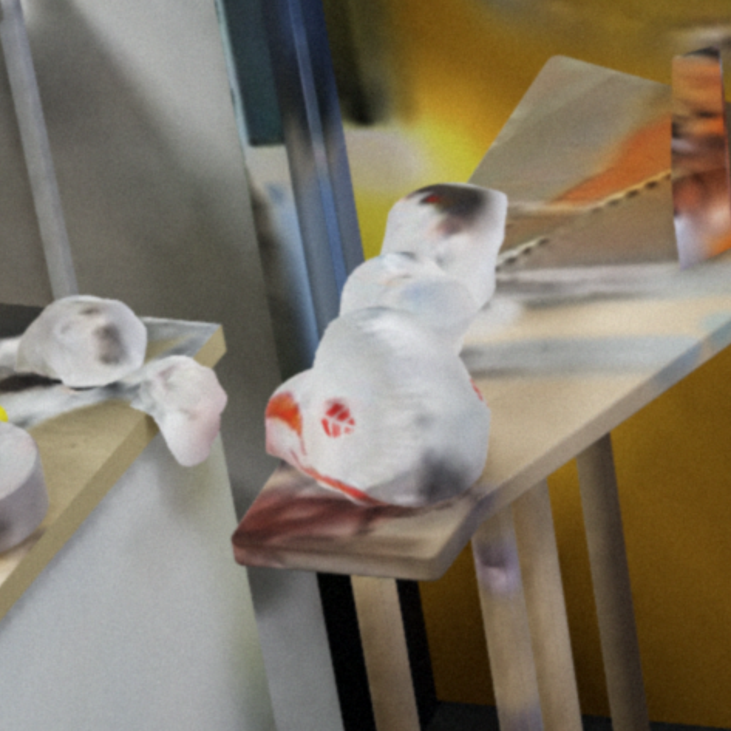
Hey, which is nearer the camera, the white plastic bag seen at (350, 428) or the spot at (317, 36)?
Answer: the white plastic bag seen at (350, 428)
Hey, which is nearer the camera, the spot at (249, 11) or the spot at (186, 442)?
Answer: the spot at (186, 442)
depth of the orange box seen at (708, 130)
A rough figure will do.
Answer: 397 centimeters
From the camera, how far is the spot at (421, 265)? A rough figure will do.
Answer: 376 centimeters
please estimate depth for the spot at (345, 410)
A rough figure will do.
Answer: 360 centimeters
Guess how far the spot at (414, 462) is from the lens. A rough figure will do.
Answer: 360 centimeters
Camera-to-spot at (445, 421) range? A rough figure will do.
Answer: 360 centimeters
